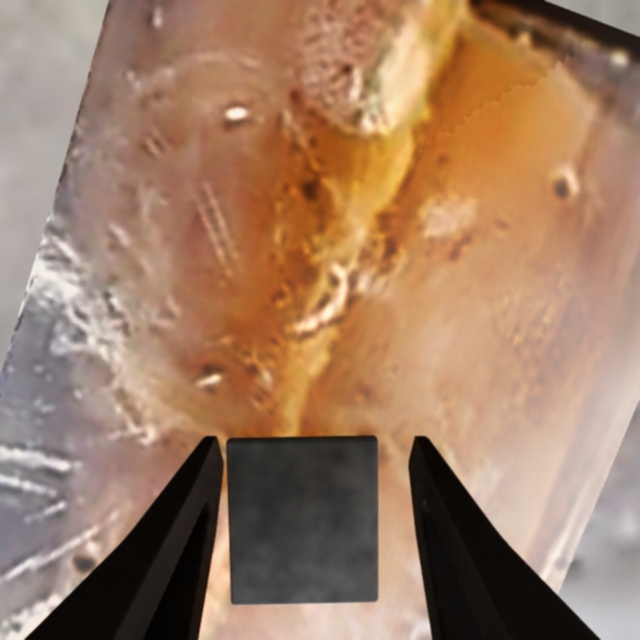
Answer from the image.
**Question:** Compute the depth of the spot at pixel (x=292, y=562) in camera coordinates. In metres, please.
**Answer:** The camera is 0.141 metres from the spot at pixel (x=292, y=562).

**Question:** From the viewpoint of this shot, is the spot at pixel (x=521, y=455) under 0.3 metres away? Return a boolean.
**Answer:** True

**Question:** Please report the distance between the lens and the spot at pixel (x=576, y=455). In metres, please.
**Answer:** Estimated at 0.144 metres.

**Question:** Range to the spot at pixel (x=440, y=159), in metres?
**Answer:** Looks like 0.135 metres.

**Question:** Find the distance between the spot at pixel (x=576, y=455) and the spot at pixel (x=47, y=468). In metres, please.
**Answer:** approx 0.192 metres

**Question:** Give me the range from the camera to the spot at pixel (x=47, y=468). In metres, please.
**Answer:** Roughly 0.141 metres from the viewpoint.

**Question:** What's the camera's distance to the spot at pixel (x=267, y=221), in metres?
**Answer:** Its depth is about 0.136 metres.

**Question:** Depth estimate for the spot at pixel (x=238, y=130), please. In metres, please.
**Answer:** The spot at pixel (x=238, y=130) sits about 0.134 metres away.

